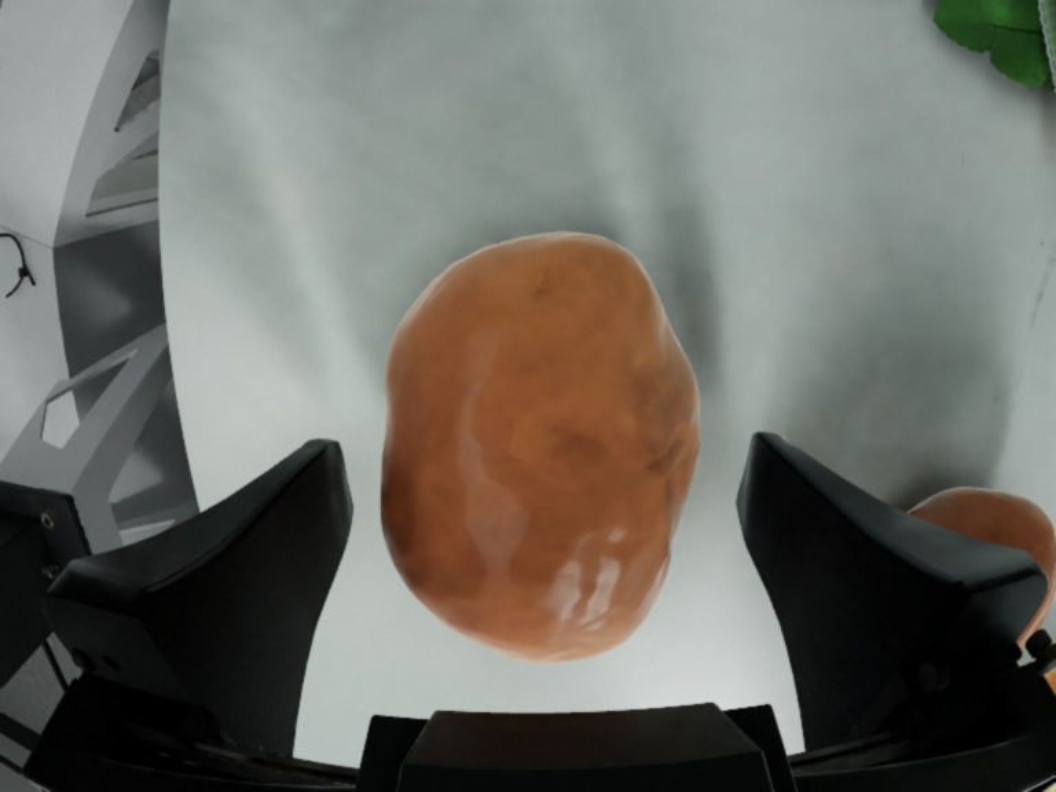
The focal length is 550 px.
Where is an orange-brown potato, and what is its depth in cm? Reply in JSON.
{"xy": [484, 473], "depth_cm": 8.2}
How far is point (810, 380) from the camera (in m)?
0.134
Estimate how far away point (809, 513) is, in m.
0.089
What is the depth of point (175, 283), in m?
0.128
